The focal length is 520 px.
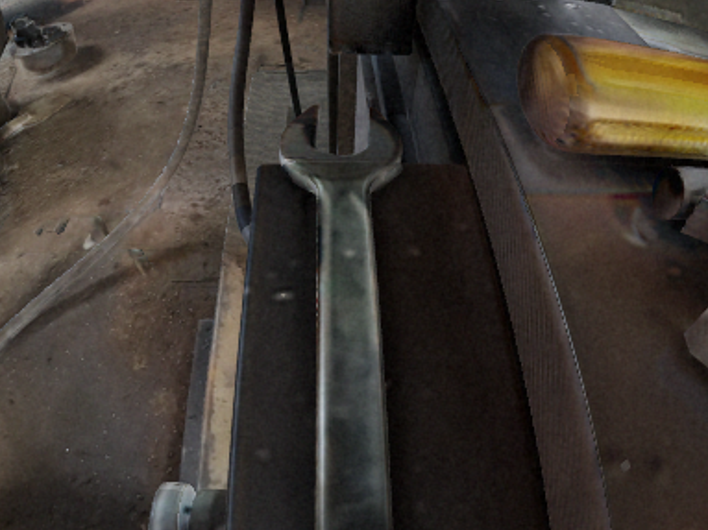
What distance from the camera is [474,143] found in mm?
153

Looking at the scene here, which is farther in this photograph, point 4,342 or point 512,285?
point 4,342

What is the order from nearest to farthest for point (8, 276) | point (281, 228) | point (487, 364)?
point (487, 364)
point (281, 228)
point (8, 276)

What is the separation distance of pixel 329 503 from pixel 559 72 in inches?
4.32

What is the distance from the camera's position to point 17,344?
1.01 metres

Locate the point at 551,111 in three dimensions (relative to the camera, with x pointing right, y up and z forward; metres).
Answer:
(0.047, 0.036, 0.113)

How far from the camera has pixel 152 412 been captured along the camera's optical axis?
0.94 meters

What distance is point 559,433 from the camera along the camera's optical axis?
9.4cm

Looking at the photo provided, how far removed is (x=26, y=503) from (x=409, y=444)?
3.337 ft

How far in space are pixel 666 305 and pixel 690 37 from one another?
25.3cm

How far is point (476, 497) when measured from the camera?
0.373ft

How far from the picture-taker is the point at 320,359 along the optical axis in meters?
0.13

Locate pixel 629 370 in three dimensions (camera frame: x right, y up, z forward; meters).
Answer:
(0.053, -0.020, 0.088)

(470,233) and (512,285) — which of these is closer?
(512,285)

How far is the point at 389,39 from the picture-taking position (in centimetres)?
23.4

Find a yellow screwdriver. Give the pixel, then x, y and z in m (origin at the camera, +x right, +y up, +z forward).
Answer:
(653, 91), at (0.073, 0.042, 0.107)

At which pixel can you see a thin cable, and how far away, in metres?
(289, 54), 1.071 metres

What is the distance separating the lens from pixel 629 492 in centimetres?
7.4

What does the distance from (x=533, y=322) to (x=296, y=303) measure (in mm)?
67
